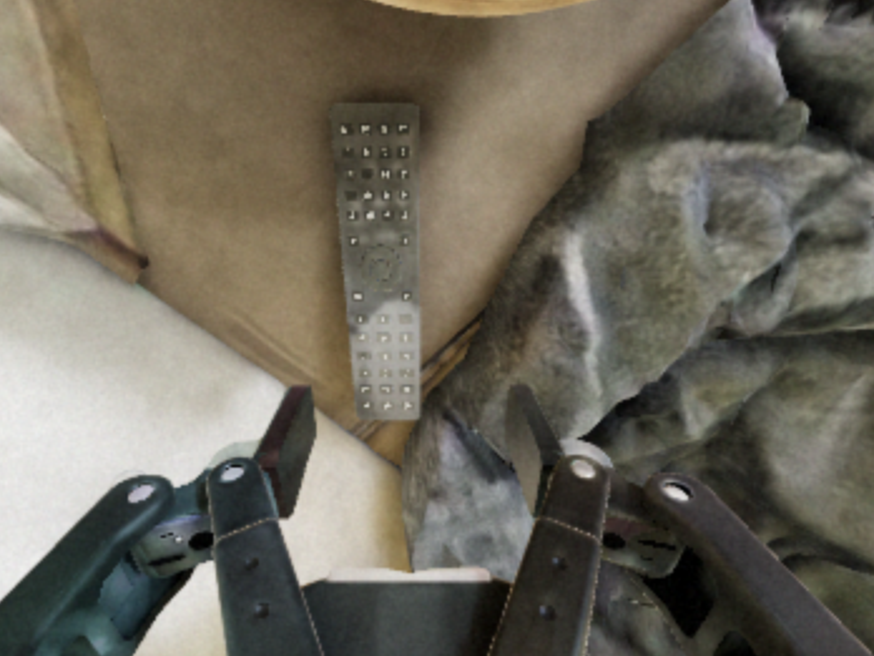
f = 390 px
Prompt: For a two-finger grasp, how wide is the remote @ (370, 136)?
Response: 4.4 cm

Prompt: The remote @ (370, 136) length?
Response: 18.2 cm

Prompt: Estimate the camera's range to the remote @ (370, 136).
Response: 19.3 cm

